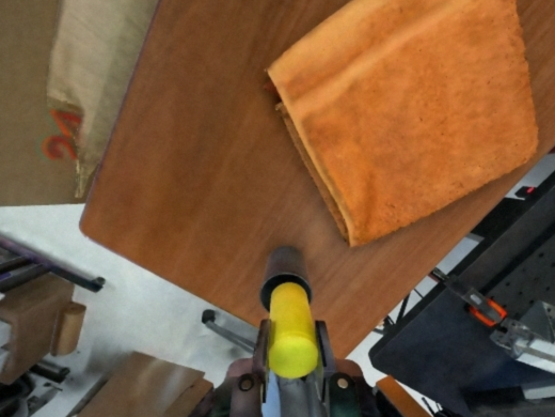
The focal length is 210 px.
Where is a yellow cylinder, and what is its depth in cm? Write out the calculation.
Pixel: (288, 308)
Edges: (293, 283), (293, 378)
Span in pixels = 378 - 283 = 95 px
Actual span ≈ 6.3 cm
Distance from the camera = focal length · actual span / span in pixels = 210 · 6.3 / 95 = 13.9 cm
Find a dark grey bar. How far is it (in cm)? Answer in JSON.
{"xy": [522, 403], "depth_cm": 31.3}
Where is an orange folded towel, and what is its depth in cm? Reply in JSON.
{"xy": [370, 72], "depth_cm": 15.5}
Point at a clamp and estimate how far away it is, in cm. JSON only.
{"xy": [481, 306], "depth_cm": 25.5}
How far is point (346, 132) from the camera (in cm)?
17.4
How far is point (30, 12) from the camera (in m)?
0.13
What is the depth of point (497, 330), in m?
0.31
